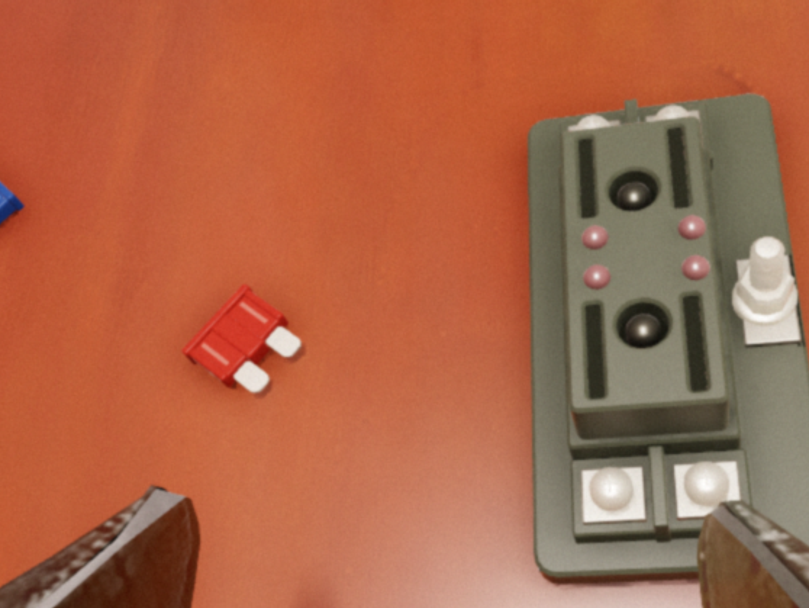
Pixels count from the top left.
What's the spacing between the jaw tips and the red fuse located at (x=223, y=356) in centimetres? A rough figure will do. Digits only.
9

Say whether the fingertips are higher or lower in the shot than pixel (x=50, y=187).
lower

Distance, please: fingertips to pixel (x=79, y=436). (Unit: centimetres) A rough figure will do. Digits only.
11

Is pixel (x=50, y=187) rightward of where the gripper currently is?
nope

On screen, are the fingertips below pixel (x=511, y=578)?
nope

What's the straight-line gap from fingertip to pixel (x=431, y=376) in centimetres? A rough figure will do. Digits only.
7

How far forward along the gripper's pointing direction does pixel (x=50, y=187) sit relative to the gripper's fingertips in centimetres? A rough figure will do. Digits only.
12

